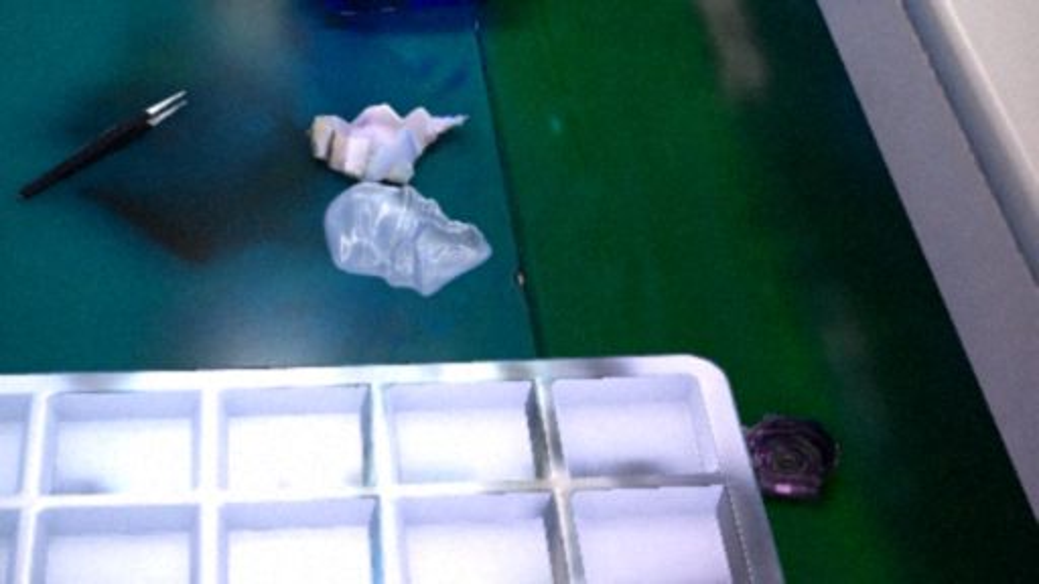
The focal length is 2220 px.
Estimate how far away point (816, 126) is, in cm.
125.9
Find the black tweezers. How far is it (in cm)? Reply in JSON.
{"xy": [57, 175], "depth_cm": 118.9}
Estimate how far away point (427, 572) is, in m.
0.70
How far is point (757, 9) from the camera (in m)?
1.36
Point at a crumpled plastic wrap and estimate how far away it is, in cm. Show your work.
Position in the image: (425, 238)
Opposite edges: (324, 212), (482, 262)
Apparent size = sqrt((482 - 324)^2 + (262 - 212)^2) = 166 px
True size: about 9.0 cm
Distance = focal length * true size / apparent size = 2220 * 9.0 / 166 = 120.4 cm
